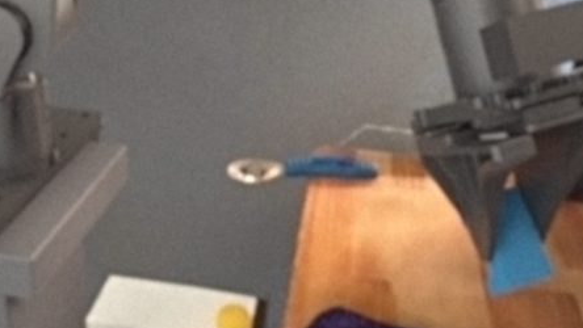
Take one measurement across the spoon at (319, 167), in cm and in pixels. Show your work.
Real size ≈ 13.4 cm
Edges: (227, 169), (378, 167)
Size in pixels = √((378 - 227)² + (169 - 167)²) = 151 px
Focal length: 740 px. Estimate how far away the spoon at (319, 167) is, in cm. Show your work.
Distance from the camera = focal length × real size / size in pixels = 740 × 13.4 / 151 = 65.7 cm
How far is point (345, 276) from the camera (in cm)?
53.4
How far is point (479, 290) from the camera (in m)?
0.521
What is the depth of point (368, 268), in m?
0.543
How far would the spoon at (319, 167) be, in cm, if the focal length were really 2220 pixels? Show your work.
Distance from the camera = focal length × real size / size in pixels = 2220 × 13.4 / 151 = 197.0 cm
